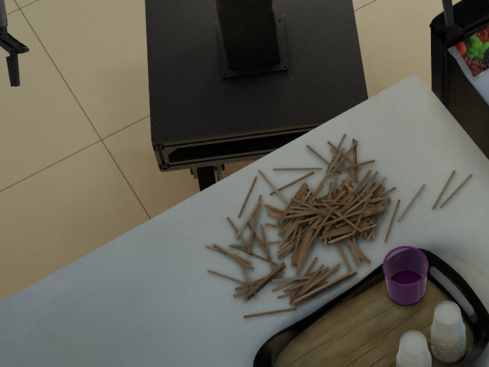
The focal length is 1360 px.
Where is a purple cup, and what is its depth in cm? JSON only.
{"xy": [402, 273], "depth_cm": 279.7}
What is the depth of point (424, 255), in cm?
271.1
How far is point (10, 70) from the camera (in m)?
2.497
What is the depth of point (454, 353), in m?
2.653
